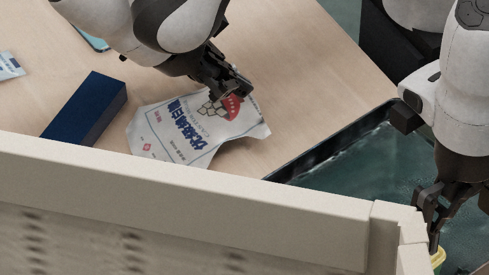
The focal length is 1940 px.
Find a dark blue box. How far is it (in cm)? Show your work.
Position in the image: (103, 91)
Edge pixels: (68, 99), (105, 129)
Size in pixels = sqrt((105 - 68)**2 + (129 - 99)**2) = 48 px
Real size ~ 6.1 cm
Distance from the camera = focal length * real size / size in pixels = 1940 * 6.1 / 48 = 246.5 cm
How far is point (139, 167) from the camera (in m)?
1.094
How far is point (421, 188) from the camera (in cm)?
205.7
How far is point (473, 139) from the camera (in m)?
1.992
